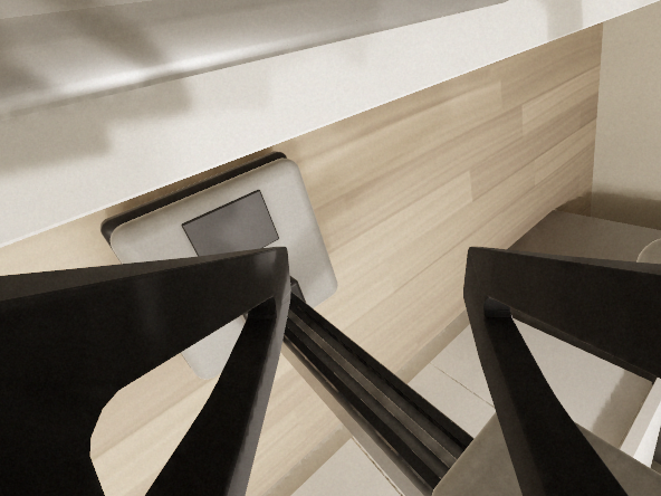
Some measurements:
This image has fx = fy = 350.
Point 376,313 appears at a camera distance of 158 centimeters.
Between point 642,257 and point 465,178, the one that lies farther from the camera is point 465,178.
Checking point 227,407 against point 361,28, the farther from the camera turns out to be point 361,28.
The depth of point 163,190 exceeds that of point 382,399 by 40 centimeters.
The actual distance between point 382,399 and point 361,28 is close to 54 centimeters.
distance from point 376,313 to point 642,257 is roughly 129 centimeters
